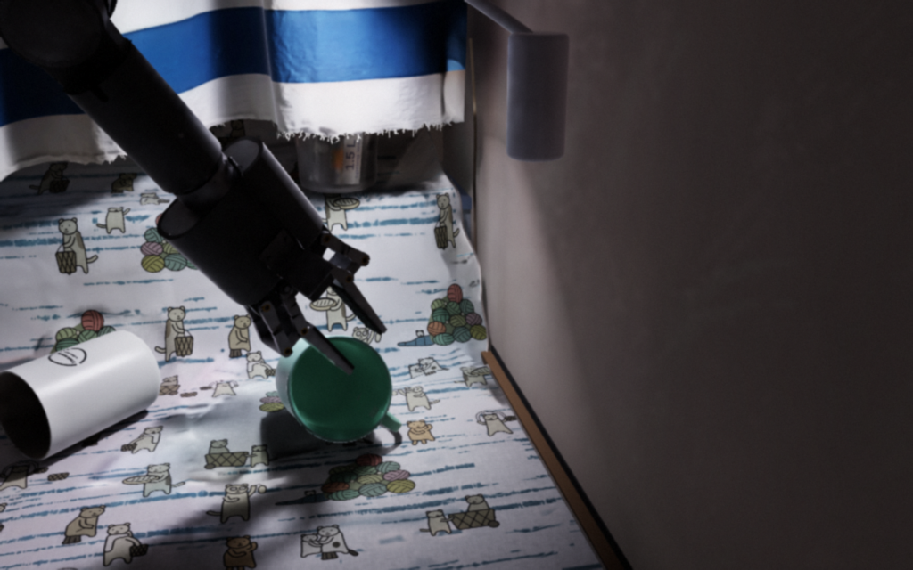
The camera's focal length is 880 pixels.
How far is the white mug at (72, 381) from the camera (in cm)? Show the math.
True span ≈ 7.8 cm
Opposite edges: (57, 350), (98, 432)
Apparent span = √((98 - 57)² + (432 - 350)²) = 92 px
Distance from the camera = focal length · true span / apparent span = 880 · 7.8 / 92 = 74.6 cm
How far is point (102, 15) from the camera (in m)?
0.488
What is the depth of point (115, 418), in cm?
76.7
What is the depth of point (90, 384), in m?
0.738
